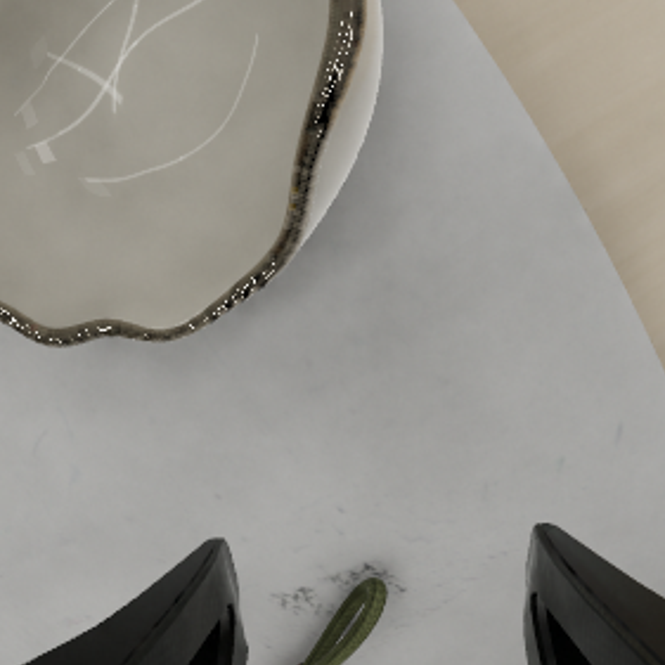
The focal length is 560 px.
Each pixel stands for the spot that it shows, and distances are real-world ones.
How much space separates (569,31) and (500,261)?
8.4cm

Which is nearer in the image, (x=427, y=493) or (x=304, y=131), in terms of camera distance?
(x=304, y=131)

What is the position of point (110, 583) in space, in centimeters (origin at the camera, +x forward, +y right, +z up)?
(22.7, -10.2, -11.5)

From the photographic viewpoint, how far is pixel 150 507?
20.9 centimetres

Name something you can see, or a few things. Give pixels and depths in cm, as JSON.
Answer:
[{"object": "keychain", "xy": [323, 651], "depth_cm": 20.5}]

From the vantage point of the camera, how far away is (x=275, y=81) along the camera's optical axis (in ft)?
0.487

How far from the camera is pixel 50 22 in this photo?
0.144 metres

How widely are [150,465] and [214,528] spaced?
0.113ft

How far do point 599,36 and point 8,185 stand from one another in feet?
0.651

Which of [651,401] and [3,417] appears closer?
[651,401]

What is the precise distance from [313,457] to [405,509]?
0.038m

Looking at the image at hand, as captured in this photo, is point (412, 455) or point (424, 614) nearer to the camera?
point (412, 455)

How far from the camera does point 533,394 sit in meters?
0.173

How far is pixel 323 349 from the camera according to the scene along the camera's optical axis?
0.586ft

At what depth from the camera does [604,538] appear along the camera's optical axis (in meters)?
0.186

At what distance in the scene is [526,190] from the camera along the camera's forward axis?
0.155 m

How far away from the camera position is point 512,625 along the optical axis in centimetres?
20.4

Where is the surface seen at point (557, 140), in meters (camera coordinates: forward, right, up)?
(0.168, 0.074, 0.063)
